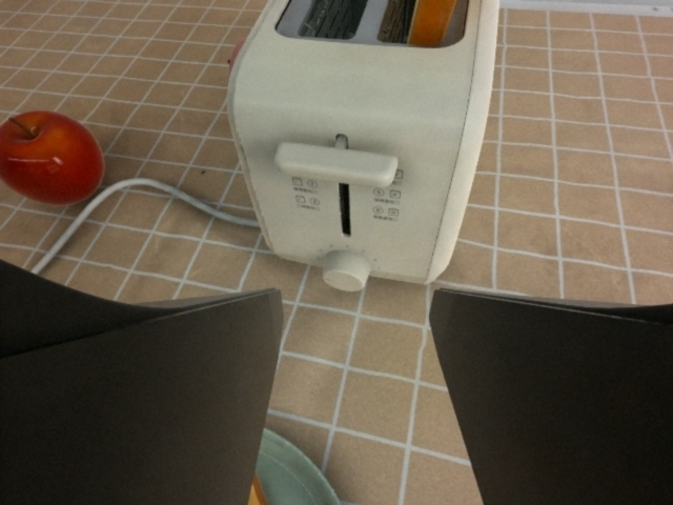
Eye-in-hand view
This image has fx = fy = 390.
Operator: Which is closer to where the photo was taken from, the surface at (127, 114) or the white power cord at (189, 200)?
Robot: The white power cord at (189, 200)
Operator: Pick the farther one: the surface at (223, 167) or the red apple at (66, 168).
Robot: The surface at (223, 167)
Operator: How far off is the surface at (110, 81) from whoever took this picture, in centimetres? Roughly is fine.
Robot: Around 46cm
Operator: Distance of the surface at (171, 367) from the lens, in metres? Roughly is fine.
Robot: Around 0.04m
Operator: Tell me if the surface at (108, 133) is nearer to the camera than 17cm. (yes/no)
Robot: No
